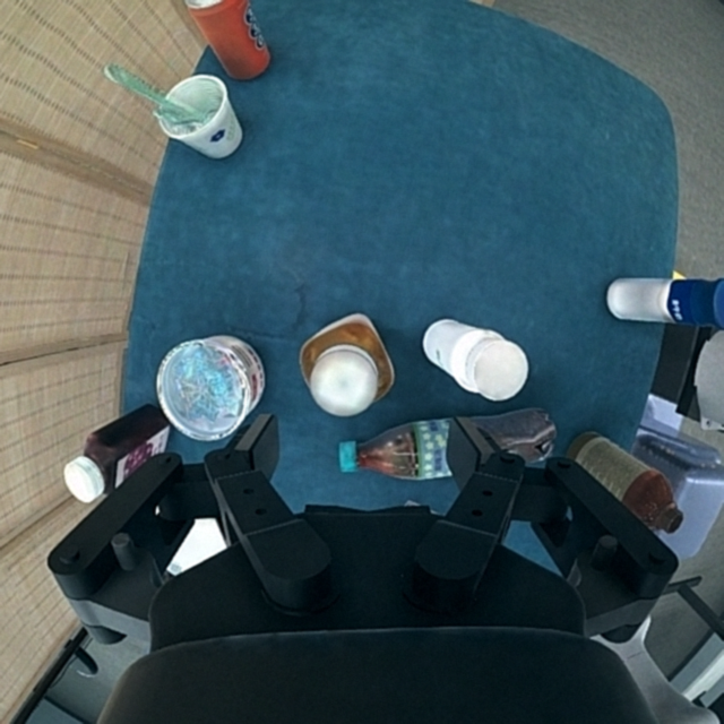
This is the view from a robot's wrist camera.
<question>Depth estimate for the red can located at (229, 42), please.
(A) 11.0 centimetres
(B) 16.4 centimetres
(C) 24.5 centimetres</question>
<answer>C</answer>
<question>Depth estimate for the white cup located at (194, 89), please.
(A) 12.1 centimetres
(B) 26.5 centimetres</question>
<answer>B</answer>
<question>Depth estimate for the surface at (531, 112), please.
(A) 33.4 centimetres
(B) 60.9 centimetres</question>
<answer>A</answer>
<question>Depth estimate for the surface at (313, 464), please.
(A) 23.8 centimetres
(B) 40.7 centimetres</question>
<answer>B</answer>
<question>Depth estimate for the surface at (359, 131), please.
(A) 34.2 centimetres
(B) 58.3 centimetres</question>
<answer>A</answer>
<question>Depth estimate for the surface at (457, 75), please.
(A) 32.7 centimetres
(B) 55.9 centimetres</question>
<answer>A</answer>
